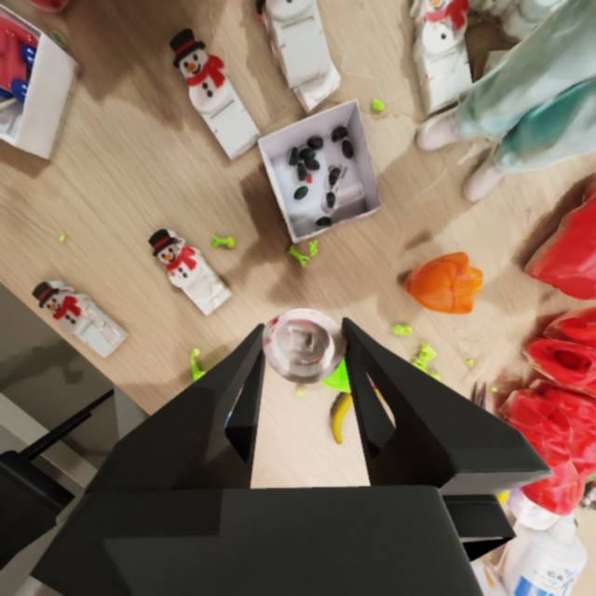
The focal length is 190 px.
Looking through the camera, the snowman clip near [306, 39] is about 12.6 cm away.
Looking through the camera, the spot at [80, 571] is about 3.0 cm away.
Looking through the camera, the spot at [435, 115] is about 14.8 cm away.
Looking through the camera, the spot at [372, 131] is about 15.5 cm away.
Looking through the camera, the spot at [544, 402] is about 16.3 cm away.
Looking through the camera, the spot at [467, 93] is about 12.8 cm away.
